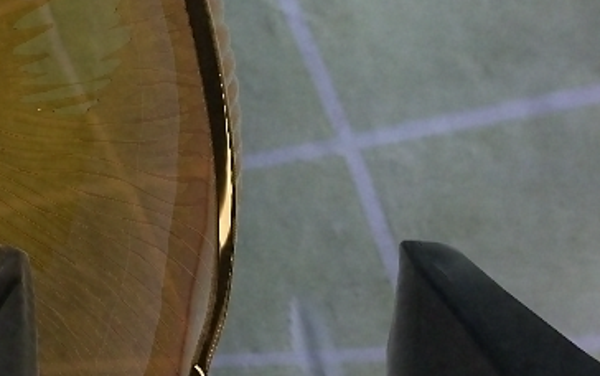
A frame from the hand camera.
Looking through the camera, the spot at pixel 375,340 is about 18.0 centimeters away.
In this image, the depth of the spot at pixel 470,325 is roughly 9.6 centimeters.
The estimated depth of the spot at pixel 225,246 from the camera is 13.1 centimeters.
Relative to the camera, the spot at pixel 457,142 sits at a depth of 15.7 centimeters.
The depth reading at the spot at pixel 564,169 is 15.2 centimeters.
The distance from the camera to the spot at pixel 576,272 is 15.9 centimeters.
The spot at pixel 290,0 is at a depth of 15.3 centimeters.
